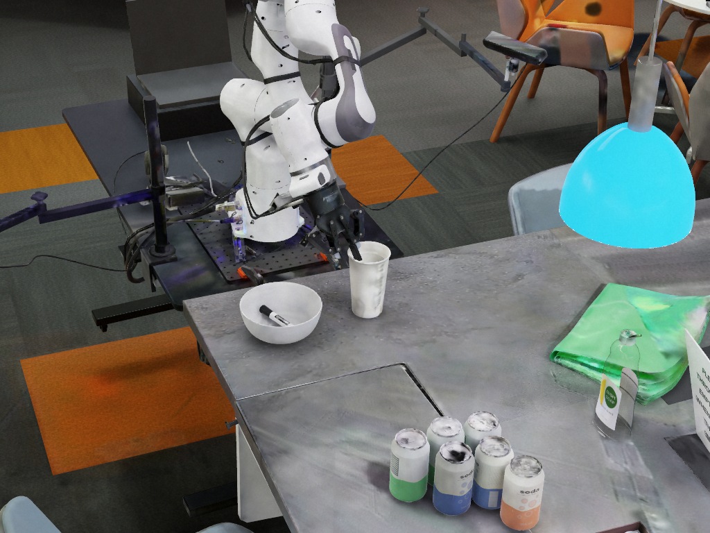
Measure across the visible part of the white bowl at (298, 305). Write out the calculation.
Real size ≈ 16.4 cm
Endpoints: (240, 312), (321, 312)
Apparent size = 321 − 240 = 81 px
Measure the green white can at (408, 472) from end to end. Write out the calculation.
Real size ≈ 12.8 cm
Endpoints: (407, 501), (411, 428)
Apparent size = √((411 − 407)² + (501 − 428)²) = 73 px
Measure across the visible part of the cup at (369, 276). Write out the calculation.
Real size ≈ 16.5 cm
Endpoints: (369, 241), (369, 318)
Apparent size = 318 − 241 = 77 px
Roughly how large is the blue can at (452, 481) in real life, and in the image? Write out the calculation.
Real size ≈ 12.8 cm
Endpoints: (450, 515), (456, 441)
Apparent size = √((456 − 450)² + (515 − 441)²) = 74 px
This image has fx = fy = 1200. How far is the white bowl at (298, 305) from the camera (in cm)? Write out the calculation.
Distance = focal length × real size / apparent size = 1200 × 16.4 / 81 = 243.0 cm
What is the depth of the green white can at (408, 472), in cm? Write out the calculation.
Distance = focal length × real size / apparent size = 1200 × 12.8 / 73 = 210.4 cm
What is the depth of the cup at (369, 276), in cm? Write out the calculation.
Distance = focal length × real size / apparent size = 1200 × 16.5 / 77 = 257.1 cm
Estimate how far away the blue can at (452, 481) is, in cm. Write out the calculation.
Distance = focal length × real size / apparent size = 1200 × 12.8 / 74 = 207.6 cm
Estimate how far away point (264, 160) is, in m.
2.88
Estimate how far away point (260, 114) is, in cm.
281.5
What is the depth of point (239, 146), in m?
3.52
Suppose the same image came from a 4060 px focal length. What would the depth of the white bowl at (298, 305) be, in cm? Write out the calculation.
Distance = focal length × real size / apparent size = 4060 × 16.4 / 81 = 822.0 cm
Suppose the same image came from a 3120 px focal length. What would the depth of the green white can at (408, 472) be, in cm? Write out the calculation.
Distance = focal length × real size / apparent size = 3120 × 12.8 / 73 = 547.1 cm
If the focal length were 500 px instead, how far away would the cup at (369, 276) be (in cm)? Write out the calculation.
Distance = focal length × real size / apparent size = 500 × 16.5 / 77 = 107.1 cm
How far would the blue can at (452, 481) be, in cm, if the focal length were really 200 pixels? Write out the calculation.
Distance = focal length × real size / apparent size = 200 × 12.8 / 74 = 34.6 cm
